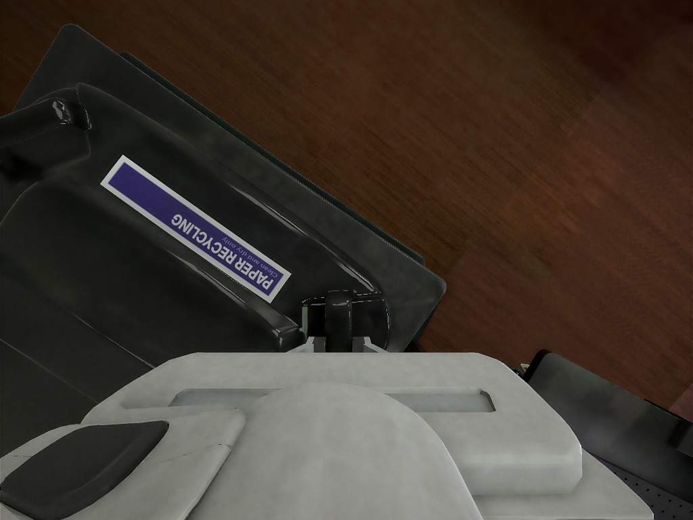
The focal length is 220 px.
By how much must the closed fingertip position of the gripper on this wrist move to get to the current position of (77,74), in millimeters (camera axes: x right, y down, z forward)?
(-267, -262, 32)

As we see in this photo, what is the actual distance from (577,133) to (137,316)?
188.5cm

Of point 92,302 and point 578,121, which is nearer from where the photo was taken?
point 92,302

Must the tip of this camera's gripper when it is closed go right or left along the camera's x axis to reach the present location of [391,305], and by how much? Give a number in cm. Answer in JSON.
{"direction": "right", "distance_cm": 5.5}

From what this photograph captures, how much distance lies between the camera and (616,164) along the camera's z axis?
1211 mm

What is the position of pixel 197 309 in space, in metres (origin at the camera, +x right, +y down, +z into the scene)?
(-0.124, 0.041, 0.186)

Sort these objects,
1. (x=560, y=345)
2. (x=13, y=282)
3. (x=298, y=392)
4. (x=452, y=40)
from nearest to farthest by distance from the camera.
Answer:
(x=298, y=392) → (x=13, y=282) → (x=452, y=40) → (x=560, y=345)

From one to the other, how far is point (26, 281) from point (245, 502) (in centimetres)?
28.4

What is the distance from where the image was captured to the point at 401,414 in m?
0.064

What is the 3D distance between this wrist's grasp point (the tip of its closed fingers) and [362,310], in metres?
0.038

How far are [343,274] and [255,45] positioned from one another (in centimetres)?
156.3

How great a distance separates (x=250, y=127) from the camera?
1192 millimetres

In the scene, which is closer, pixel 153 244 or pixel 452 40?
pixel 153 244

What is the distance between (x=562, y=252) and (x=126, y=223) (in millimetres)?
1734

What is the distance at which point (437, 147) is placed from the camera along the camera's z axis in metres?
1.202

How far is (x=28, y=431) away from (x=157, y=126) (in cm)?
28.5

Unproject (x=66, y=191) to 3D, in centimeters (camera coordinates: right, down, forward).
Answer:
(-23.0, -5.7, 18.4)

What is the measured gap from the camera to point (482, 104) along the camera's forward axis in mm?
1191

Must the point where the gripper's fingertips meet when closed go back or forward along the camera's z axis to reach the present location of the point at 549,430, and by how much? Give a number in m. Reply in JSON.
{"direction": "back", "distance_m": 0.113}

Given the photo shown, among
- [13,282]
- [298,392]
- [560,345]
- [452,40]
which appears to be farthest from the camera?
[560,345]

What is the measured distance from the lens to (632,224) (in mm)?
1230

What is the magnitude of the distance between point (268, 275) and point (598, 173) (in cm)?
182.3

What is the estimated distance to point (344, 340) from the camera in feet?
0.616

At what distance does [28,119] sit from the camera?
0.182m

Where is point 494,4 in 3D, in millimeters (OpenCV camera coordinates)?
(768, -1326, 1162)

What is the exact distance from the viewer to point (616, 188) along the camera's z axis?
121.9 centimetres

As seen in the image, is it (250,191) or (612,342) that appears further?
(612,342)
